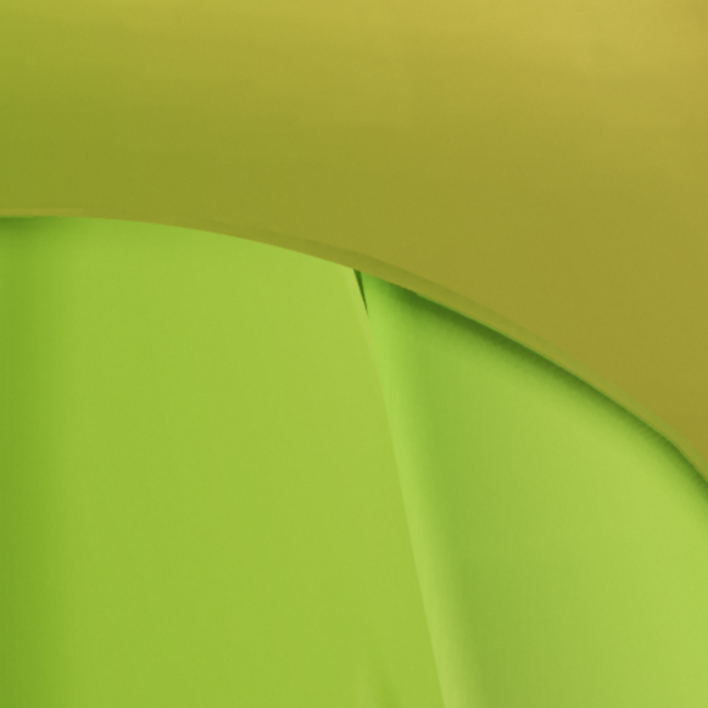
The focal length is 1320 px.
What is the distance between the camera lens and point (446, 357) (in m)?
0.021

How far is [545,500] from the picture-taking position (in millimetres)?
20

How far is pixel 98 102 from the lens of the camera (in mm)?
19

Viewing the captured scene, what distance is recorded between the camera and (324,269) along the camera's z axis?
61 millimetres

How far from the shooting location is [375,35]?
0.81 inches

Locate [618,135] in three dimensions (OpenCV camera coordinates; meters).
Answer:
(0.004, -0.003, 0.020)

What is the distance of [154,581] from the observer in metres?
0.025

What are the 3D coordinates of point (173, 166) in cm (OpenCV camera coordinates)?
(-0.3, -0.3, 1.8)

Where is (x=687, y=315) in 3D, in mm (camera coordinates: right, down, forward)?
(5, -1, 19)

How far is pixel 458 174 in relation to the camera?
0.063ft

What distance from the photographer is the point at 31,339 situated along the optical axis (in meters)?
0.022

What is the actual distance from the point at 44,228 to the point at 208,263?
0.013m

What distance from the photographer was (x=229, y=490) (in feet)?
0.108

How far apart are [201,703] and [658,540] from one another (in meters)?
0.011
